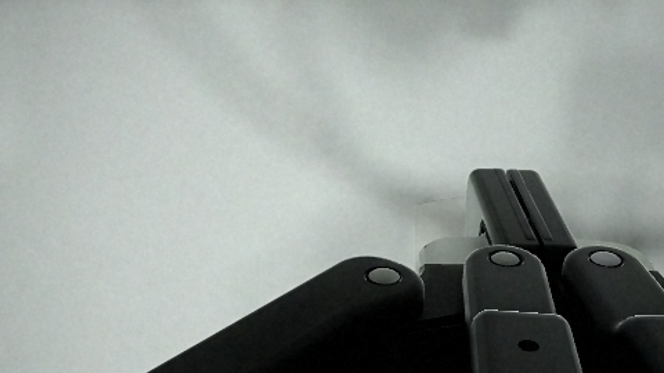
(1) How far to go forward till I'm level with the spot at (241,250)?
Solution: 77 mm.
(2) How far to go forward till I'm level with the spot at (31,247)?
Solution: 77 mm.
(3) According to the camera on the gripper, do we move up or down to point at the spot at (31,247)?
Solution: Down.
(4) Sideways adjustment for the spot at (241,250)?
Solution: Left by 63 mm.
(5) up/down in my cam frame to face the spot at (241,250)
Solution: Down.
